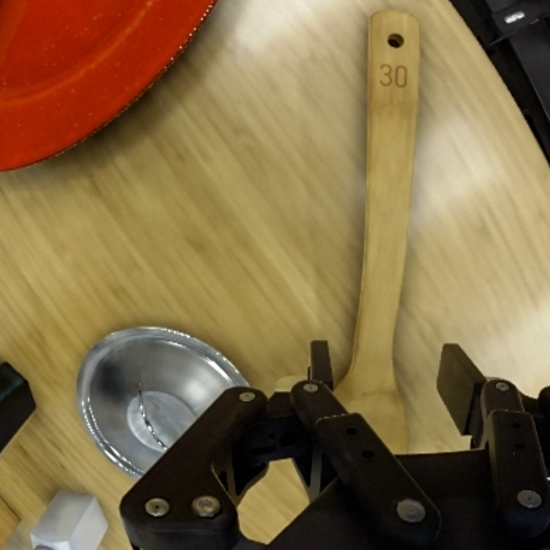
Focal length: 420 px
So which is further, the surface at (132, 146) or the surface at (285, 452)?
=> The surface at (132, 146)
How much distance separates the camera from the salt shaker at (54, 536) in mm?
=> Around 225 millimetres
closest to cam between the surface at (9, 545) and the wooden slotted spatula at (370, 357)?
=> The wooden slotted spatula at (370, 357)
Report the depth value at the surface at (535, 363). [mm]
=> Around 215 millimetres
Estimate depth: the surface at (236, 111). [mm]
=> Around 197 millimetres
